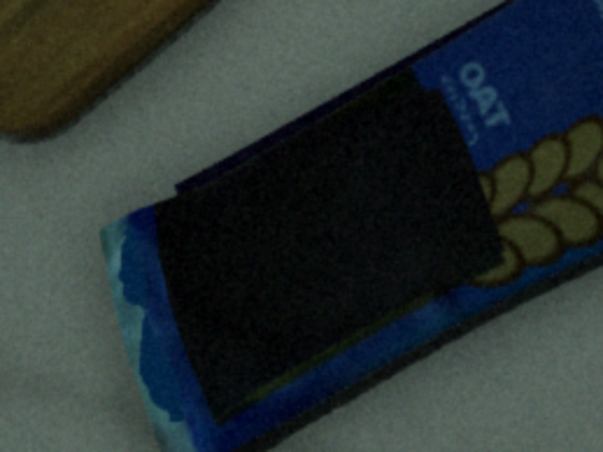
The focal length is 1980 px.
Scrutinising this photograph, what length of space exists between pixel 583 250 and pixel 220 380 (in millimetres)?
64

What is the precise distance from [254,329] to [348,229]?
2.2cm

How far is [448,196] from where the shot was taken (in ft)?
1.028

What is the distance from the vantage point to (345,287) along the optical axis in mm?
317

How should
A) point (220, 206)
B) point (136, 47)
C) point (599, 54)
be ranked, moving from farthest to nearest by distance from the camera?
1. point (136, 47)
2. point (220, 206)
3. point (599, 54)

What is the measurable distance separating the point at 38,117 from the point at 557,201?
102 mm

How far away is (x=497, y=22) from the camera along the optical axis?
316 mm

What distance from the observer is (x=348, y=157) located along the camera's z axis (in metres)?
0.322

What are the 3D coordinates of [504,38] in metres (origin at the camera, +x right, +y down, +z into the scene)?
(0.032, -0.030, 0.314)

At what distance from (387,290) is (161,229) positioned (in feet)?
0.144

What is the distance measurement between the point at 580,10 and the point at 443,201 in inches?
1.44

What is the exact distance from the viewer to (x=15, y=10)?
36.2cm

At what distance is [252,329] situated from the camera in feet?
1.055

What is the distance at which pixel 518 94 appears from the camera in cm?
31.1

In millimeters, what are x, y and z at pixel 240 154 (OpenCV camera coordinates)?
(-11, -12, 344)

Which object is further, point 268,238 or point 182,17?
point 182,17

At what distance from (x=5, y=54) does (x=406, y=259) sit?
0.093m

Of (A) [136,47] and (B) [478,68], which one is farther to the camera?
(A) [136,47]

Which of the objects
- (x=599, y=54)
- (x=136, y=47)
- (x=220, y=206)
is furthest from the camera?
(x=136, y=47)

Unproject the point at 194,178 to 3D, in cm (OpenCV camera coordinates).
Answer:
(-1.9, -0.8, 34.8)

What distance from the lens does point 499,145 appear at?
1.019ft

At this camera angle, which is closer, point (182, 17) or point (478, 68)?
point (478, 68)

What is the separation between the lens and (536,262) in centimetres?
30.7
